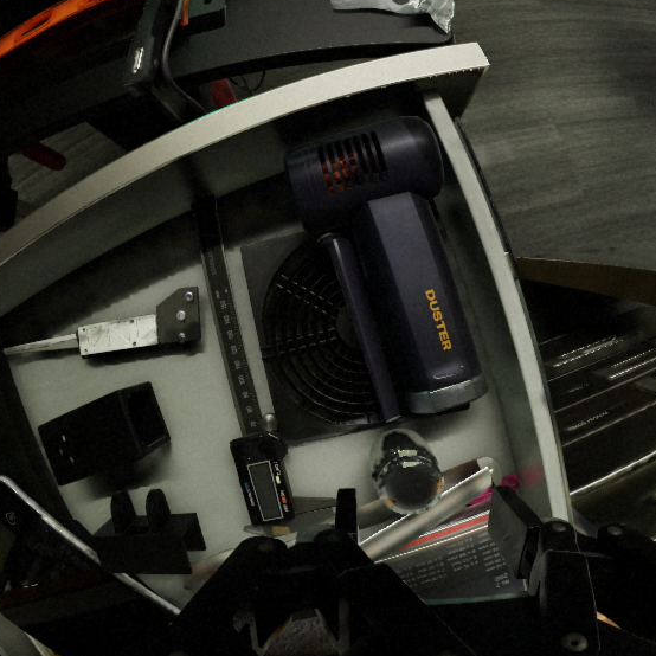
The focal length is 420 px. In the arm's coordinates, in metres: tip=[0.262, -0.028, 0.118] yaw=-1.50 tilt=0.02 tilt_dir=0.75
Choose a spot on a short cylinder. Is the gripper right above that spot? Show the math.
Short cylinder: at (422, 486)
Spot straight below the gripper: (407, 466)
Error right in the picture ≈ 0.008 m
Error up in the picture ≈ -0.011 m
Picture right, in the arm's axes = (cos(yaw), sin(yaw)) = (cos(-1.50), sin(-1.50)) = (0.071, -0.997)
Picture up, in the arm's axes = (-sin(yaw), cos(yaw)) = (0.997, 0.071)
Move = error right × picture right + error up × picture up = 0.008 × (0.071, -0.997) + (-0.011) × (0.997, 0.071) = (-0.010, -0.009) m
New position = tip + move = (0.262, -0.028) + (-0.010, -0.009) = (0.252, -0.037) m
Length of the move = √((-0.010)² + (-0.009)²) = 0.013 m
Lined up (within 0.02 m)? 0.013 < 0.02, so yes
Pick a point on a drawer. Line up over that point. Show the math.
Drawer: at (570, 418)
Spot straight below the gripper: (407, 466)
Error right in the picture ≈ 0.219 m
Error up in the picture ≈ -0.027 m, after correcting for the viewing angle (in raw pixels, the point is above the landing spot)
Picture right, in the arm's axes = (cos(yaw), sin(yaw)) = (cos(-1.50), sin(-1.50)) = (0.071, -0.997)
Picture up, in the arm's axes = (-sin(yaw), cos(yaw)) = (0.997, 0.071)
Move = error right × picture right + error up × picture up = 0.219 × (0.071, -0.997) + (-0.027) × (0.997, 0.071) = (-0.011, -0.220) m
New position = tip + move = (0.262, -0.028) + (-0.011, -0.220) = (0.251, -0.248) m
Length of the move = √((-0.011)² + (-0.220)²) = 0.220 m
Lined up before the move (within 0.02 m)? 0.220 ≥ 0.02, so no
